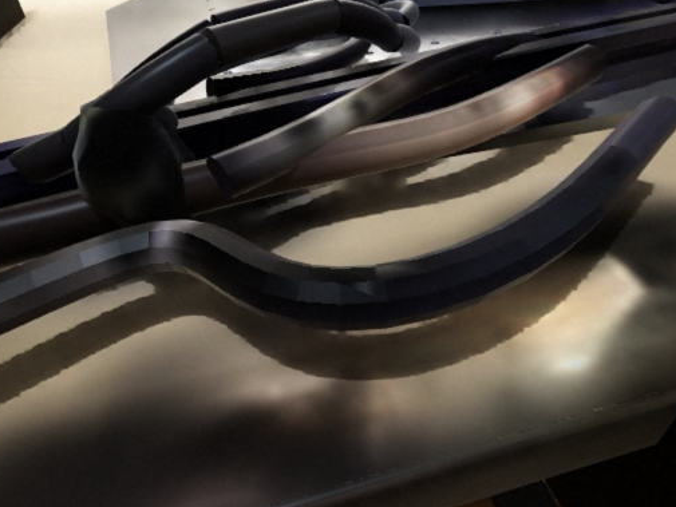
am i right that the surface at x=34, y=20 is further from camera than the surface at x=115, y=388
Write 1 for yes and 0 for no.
1
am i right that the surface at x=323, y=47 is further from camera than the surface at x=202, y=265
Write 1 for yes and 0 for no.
1
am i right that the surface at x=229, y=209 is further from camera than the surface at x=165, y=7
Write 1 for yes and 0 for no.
0
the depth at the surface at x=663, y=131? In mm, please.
120 millimetres
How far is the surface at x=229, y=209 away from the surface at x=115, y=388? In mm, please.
68 millimetres
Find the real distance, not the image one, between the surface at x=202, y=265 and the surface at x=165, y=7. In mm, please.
375 millimetres
